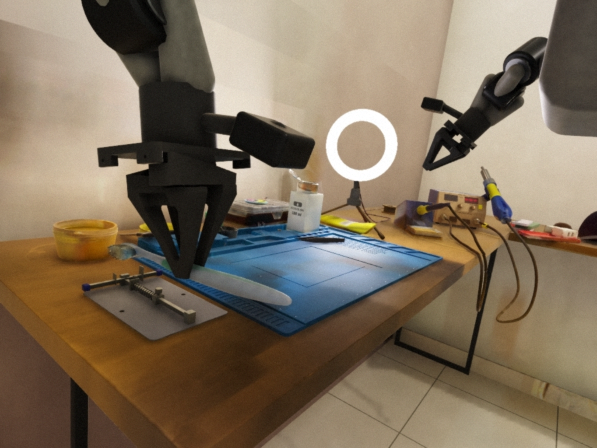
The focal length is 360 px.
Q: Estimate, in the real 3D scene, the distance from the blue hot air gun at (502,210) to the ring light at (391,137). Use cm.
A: 44.0
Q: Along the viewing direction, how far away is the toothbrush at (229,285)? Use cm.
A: 26.5
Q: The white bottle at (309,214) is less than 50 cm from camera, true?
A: No.
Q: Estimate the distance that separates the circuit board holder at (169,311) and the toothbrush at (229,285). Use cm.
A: 10.1
